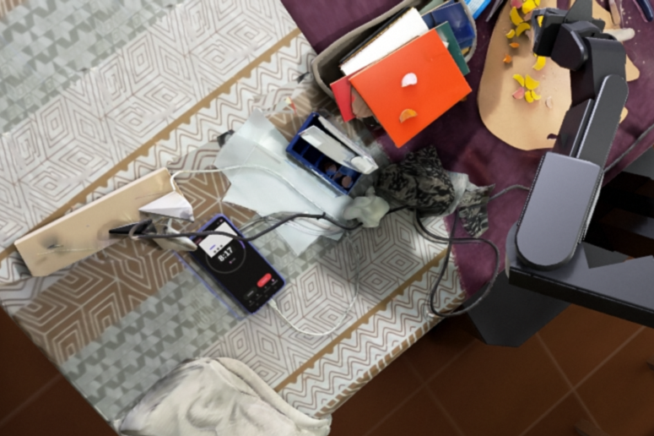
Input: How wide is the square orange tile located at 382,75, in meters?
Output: That'd be about 0.15m.
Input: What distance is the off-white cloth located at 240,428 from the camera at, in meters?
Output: 1.63m from the camera.
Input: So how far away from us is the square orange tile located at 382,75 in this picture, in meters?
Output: 1.54m from the camera.
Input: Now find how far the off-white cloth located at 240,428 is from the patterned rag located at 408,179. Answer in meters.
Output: Somewhere around 0.49m.
